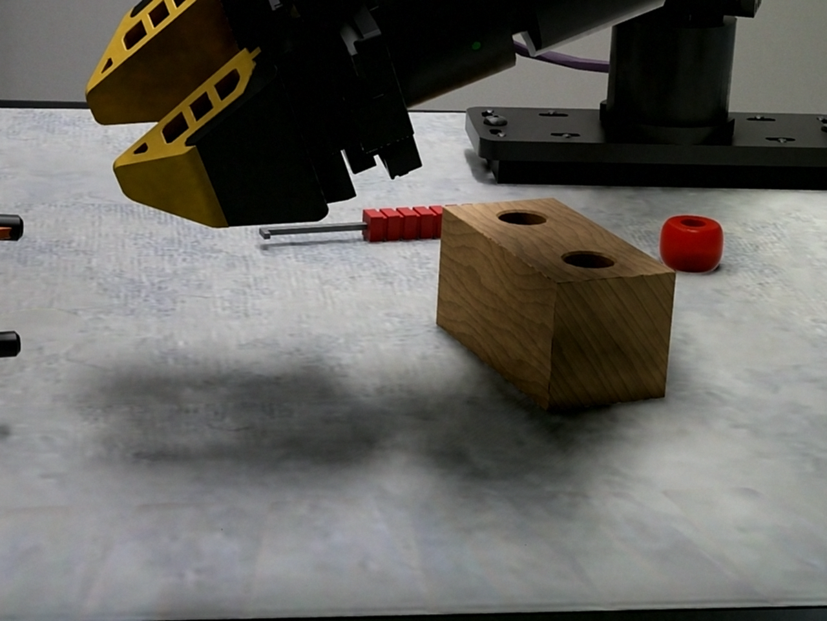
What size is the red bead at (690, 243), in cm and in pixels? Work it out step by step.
Physical size ≈ 2.8 cm
Edge pixels: (659, 240), (723, 247)
Apparent size = √((723 - 659)² + (247 - 240)²) = 64 px
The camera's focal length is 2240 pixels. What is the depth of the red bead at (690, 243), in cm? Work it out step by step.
Depth = focal length × physical size / apparent size = 2240 × 2.8 / 64 = 98.0 cm
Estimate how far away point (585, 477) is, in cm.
77.0
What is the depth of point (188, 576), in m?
0.683
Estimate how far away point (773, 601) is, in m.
0.686
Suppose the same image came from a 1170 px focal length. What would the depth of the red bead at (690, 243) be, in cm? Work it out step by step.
Depth = focal length × physical size / apparent size = 1170 × 2.8 / 64 = 51.2 cm
